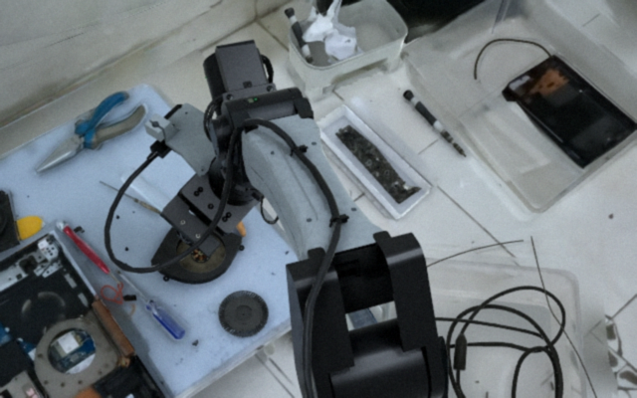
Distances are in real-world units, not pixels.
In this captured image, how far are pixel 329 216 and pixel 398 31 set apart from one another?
1.029 m

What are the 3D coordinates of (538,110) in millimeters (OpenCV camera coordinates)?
(387, -154, 1622)

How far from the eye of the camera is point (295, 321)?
62.8 cm

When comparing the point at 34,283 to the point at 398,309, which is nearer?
the point at 398,309

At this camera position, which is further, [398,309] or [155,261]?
[155,261]

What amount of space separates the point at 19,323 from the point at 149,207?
216 mm

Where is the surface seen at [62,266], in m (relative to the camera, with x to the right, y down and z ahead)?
(-0.300, 0.079, 1.081)

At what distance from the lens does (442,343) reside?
4.415 ft

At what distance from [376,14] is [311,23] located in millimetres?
147

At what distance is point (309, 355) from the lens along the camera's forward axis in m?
0.561

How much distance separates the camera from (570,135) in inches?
62.91

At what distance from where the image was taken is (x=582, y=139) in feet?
5.234

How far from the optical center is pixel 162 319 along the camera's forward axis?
107.3cm

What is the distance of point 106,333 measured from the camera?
1.049m

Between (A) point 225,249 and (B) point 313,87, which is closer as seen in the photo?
(A) point 225,249

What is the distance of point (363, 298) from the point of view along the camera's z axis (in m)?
0.640

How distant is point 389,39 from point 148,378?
0.848m
